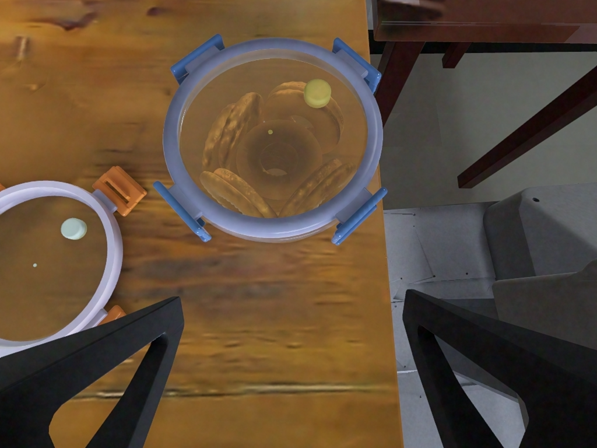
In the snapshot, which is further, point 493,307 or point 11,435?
point 493,307

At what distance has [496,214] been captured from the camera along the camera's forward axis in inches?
22.81

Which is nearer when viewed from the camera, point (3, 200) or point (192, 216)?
point (192, 216)

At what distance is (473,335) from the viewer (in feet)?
0.24

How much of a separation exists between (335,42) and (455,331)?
16.5cm

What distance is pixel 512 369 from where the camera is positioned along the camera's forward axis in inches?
2.44

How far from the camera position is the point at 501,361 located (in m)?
0.07

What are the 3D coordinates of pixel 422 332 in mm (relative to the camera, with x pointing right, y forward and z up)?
(44, 106, -38)

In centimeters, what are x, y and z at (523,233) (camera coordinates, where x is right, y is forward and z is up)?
(38.5, 51.4, -1.6)

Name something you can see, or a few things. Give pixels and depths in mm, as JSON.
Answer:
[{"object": "clear lid", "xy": [241, 121], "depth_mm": 164}]

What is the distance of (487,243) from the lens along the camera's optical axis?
24.03 inches

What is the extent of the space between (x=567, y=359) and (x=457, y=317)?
2.7 cm

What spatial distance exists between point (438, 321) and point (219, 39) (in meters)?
0.18

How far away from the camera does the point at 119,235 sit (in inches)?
8.28

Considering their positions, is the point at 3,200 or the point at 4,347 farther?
the point at 3,200

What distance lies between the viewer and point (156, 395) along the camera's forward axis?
0.10m

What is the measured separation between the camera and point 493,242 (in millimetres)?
592

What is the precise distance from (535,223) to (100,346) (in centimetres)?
61.2
